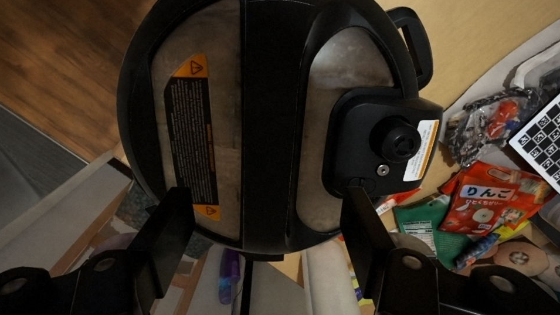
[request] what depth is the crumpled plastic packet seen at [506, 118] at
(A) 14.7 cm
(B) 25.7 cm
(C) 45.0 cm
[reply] C
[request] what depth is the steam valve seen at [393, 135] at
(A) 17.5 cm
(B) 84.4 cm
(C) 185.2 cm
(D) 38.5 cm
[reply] A
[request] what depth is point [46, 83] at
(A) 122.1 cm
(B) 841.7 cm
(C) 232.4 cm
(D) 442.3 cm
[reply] A
